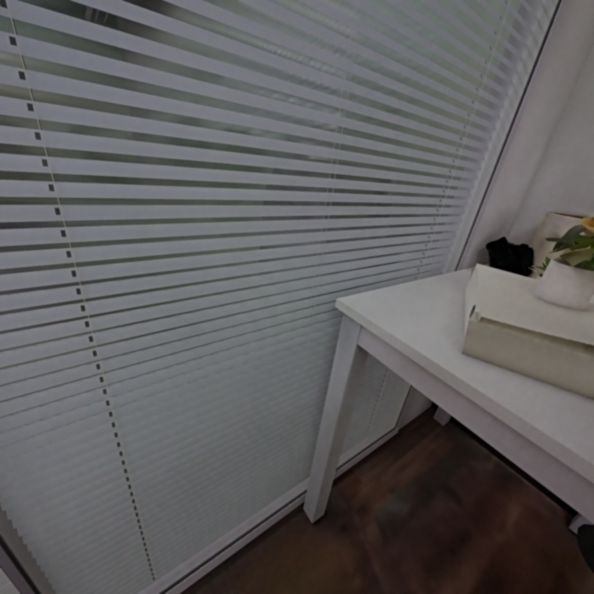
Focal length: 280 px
Estimate the depth separation of point (x=183, y=590) relative to point (x=584, y=492). -> By about 0.407 m.
Estimate the depth separation of point (x=480, y=441) relative to point (x=336, y=497). -> By about 0.244 m.
Estimate the depth separation of point (x=308, y=522) relative to the orange flowers located at (x=560, y=284). -> By about 0.422 m.
Find the depth of point (x=527, y=362). -> Looks like 0.406 m.
what is distance of point (x=577, y=12) to the camera -> 0.651 m or so.
how far is it the orange flowers located at (x=560, y=284) to point (x=183, y=590) -> About 1.081 m.
